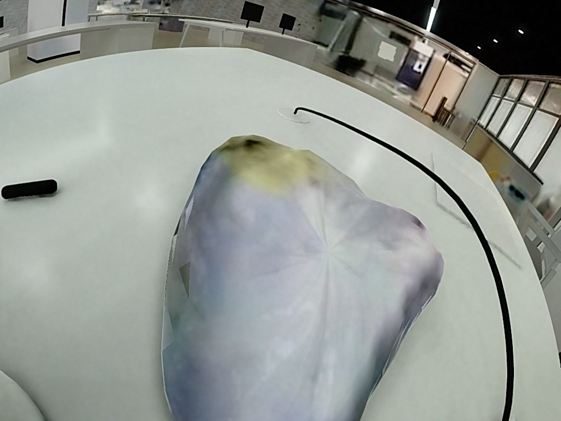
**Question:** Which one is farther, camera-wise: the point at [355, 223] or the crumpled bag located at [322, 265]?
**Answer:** The point at [355, 223]

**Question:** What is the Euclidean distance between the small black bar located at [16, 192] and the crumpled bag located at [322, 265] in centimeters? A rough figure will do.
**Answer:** About 25 cm

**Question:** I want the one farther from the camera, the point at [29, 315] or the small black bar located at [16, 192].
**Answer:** The small black bar located at [16, 192]

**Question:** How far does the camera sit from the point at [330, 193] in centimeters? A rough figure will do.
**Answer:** About 18 cm

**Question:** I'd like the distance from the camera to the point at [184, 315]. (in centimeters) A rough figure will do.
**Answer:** About 10 cm

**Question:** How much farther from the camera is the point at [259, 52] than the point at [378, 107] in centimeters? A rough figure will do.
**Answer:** About 24 cm

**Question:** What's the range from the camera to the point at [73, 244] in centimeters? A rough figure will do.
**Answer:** About 13 cm

